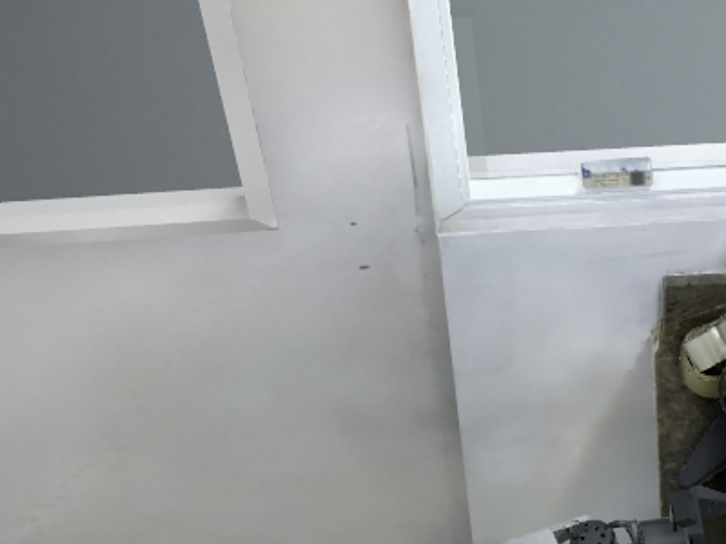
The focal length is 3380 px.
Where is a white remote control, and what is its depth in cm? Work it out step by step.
Position in the image: (594, 171)
Endpoints: (581, 175), (651, 171)
Size in the image = √((651 - 581)² + (175 - 171)²) = 70 px
Physical size ≈ 9.4 cm
Distance = focal length · physical size / size in the image = 3380 · 9.4 / 70 = 453.9 cm
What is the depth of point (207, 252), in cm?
468.7
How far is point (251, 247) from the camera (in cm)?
468.1
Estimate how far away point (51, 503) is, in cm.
537.5
